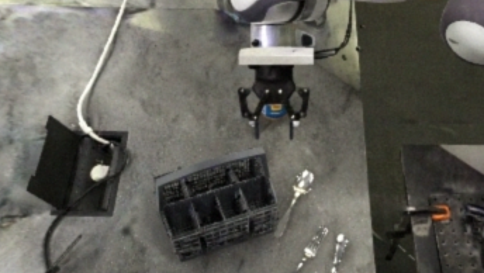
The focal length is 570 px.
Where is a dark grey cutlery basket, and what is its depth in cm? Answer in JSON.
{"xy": [215, 207], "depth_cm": 118.2}
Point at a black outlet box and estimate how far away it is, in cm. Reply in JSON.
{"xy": [62, 137], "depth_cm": 130.9}
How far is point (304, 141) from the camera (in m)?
1.34
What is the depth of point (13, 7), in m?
1.62
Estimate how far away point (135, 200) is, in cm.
125.4
